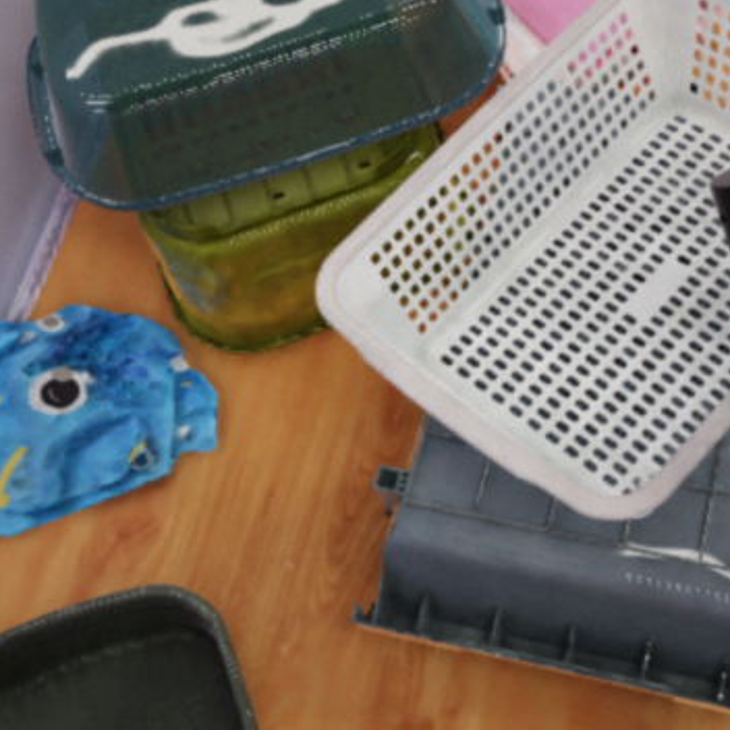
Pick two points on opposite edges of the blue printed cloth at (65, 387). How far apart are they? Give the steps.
Actual size ≈ 17.1 cm
Endpoints: (55, 313), (83, 507)
Size in pixels = √((83 − 55)² + (507 − 313)²) = 196 px
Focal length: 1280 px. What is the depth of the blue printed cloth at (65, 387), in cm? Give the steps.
Depth = focal length × actual size / size in pixels = 1280 × 17.1 / 196 = 111.7 cm
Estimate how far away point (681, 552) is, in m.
0.824
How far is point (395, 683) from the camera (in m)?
0.960
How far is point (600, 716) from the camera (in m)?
0.940
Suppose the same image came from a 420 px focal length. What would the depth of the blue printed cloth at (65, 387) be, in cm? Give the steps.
Depth = focal length × actual size / size in pixels = 420 × 17.1 / 196 = 36.6 cm
